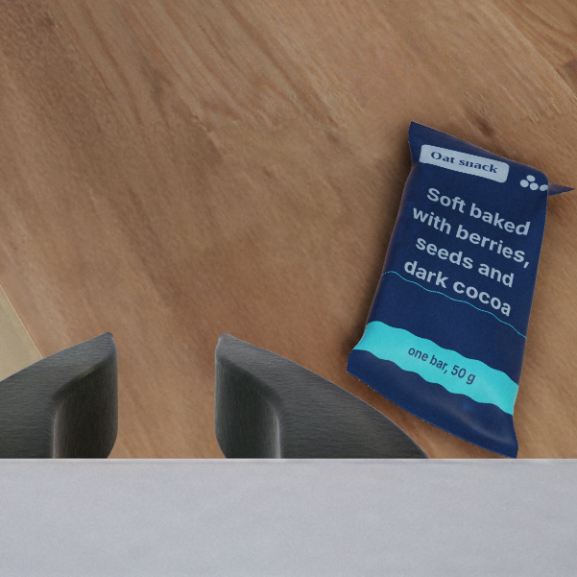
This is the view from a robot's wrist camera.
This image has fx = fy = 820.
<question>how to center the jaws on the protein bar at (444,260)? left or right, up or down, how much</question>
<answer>3.8 inches right and 0.6 inches up</answer>
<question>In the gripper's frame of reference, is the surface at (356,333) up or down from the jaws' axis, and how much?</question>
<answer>0.4 inches down</answer>
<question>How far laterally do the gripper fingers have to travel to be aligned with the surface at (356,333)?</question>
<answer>2.7 inches right</answer>
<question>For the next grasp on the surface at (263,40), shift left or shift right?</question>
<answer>right</answer>
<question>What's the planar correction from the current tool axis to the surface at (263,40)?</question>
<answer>1.6 inches right and 3.9 inches up</answer>
